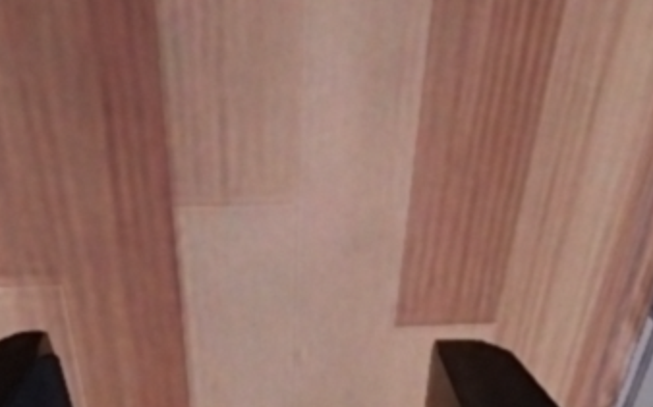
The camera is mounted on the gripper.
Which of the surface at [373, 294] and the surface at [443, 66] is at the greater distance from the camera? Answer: The surface at [373, 294]
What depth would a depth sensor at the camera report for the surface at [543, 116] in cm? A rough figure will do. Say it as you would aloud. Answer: Sixteen centimetres
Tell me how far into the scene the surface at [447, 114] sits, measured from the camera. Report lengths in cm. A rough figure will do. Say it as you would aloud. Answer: Sixteen centimetres
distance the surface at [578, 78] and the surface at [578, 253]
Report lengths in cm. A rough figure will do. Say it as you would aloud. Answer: Five centimetres
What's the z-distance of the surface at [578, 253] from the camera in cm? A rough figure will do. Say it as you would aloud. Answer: Eighteen centimetres
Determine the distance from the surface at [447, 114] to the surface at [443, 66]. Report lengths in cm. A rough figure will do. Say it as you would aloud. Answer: One centimetre
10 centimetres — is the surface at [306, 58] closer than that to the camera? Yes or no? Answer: No
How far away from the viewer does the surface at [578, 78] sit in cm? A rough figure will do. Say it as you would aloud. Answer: Sixteen centimetres
